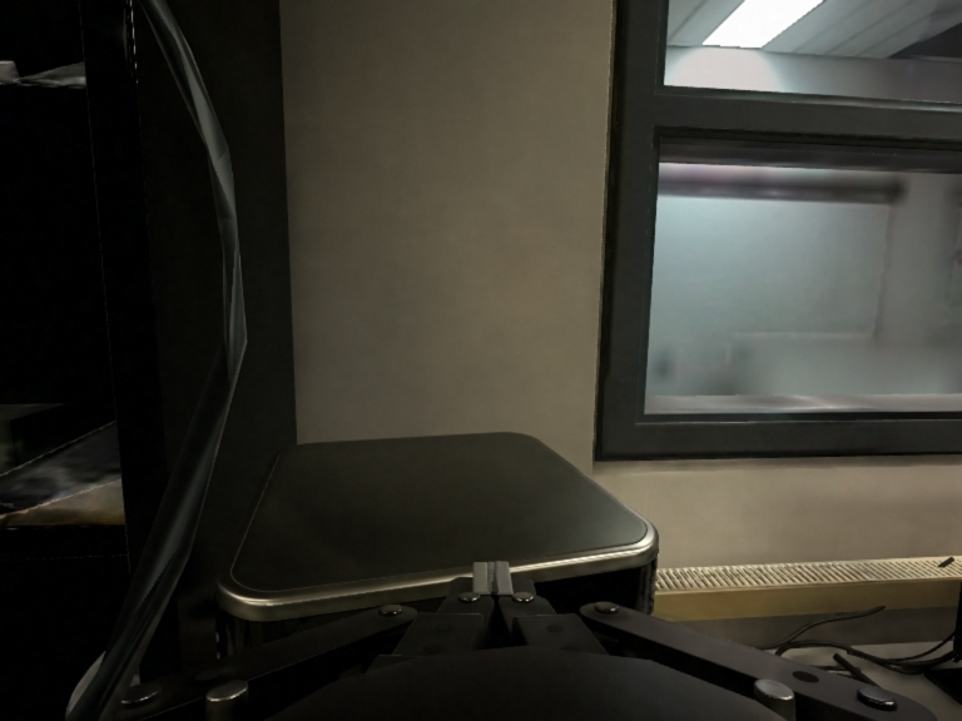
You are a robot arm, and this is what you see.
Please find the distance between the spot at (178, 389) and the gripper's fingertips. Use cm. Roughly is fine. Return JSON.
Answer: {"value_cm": 29}
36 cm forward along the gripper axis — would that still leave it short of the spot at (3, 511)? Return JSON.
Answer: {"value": false}
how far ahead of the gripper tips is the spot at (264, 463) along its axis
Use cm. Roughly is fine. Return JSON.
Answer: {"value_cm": 36}
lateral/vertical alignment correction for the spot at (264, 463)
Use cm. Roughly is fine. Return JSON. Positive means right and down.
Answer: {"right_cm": -23, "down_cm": -2}
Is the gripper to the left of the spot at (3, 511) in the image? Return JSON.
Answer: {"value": false}
